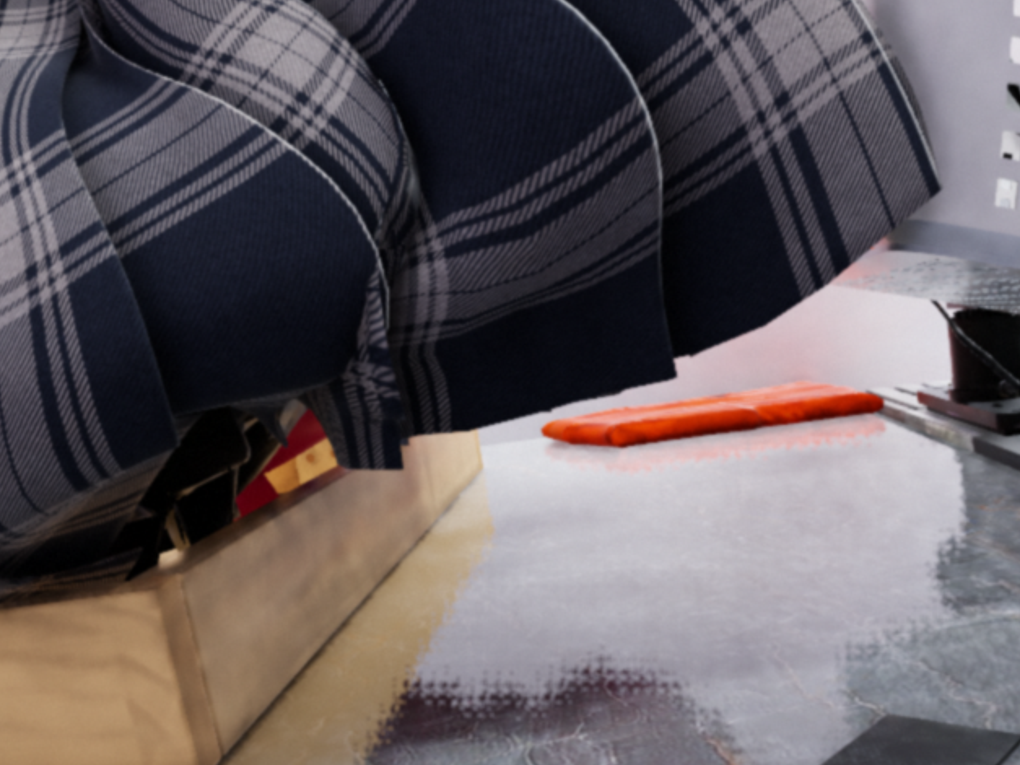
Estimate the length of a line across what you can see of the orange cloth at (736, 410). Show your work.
True span ≈ 27.2 cm
Edges: (551, 437), (865, 392)
Span in the image = √((865 - 551)² + (437 - 392)²) = 317 px
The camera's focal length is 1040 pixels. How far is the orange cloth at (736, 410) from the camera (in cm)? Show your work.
Distance = focal length · true span / span in the image = 1040 · 27.2 / 317 = 89.2 cm
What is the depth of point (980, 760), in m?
0.207
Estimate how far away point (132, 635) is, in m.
0.254
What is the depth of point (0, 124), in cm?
19.9
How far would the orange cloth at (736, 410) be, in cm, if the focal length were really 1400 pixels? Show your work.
Distance = focal length · true span / span in the image = 1400 · 27.2 / 317 = 120.1 cm
